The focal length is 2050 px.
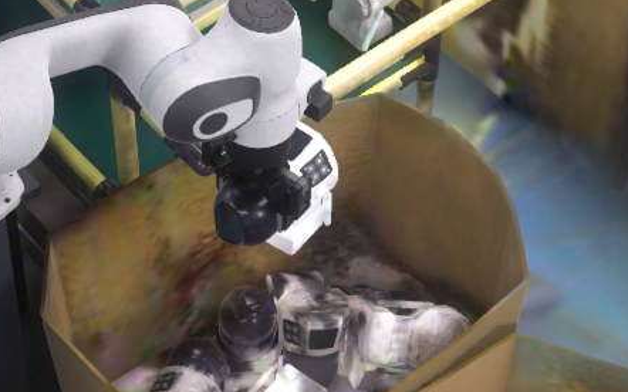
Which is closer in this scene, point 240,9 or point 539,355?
point 240,9

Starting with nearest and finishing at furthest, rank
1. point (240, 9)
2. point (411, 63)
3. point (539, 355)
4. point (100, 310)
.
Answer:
1. point (240, 9)
2. point (539, 355)
3. point (100, 310)
4. point (411, 63)

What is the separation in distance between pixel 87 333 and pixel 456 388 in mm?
561

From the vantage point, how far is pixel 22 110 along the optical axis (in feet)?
6.369

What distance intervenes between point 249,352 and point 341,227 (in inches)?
8.98

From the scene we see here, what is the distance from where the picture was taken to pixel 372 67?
2.618 metres

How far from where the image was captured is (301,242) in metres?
2.442

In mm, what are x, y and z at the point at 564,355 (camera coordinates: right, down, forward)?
(317, 202, 2590)

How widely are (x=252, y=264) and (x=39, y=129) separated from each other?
1082 mm

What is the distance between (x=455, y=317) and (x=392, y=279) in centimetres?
19.9

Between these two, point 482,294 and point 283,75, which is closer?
point 283,75

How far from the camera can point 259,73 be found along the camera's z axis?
210.9 cm

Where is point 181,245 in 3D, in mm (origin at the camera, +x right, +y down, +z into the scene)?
(-186, 69, 2877)

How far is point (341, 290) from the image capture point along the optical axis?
3031 millimetres

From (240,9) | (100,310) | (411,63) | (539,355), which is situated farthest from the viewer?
(411,63)

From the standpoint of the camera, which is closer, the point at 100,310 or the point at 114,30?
the point at 114,30

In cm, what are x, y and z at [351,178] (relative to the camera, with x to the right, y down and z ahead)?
(5.4, -2.5, 293.4)

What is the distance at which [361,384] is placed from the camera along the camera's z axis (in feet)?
9.797

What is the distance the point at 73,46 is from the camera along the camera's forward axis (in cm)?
208.5

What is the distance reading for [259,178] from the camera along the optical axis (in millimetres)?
2278

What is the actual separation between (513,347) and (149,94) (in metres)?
0.731

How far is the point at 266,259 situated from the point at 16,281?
1.447ft

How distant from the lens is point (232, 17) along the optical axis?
2086 mm
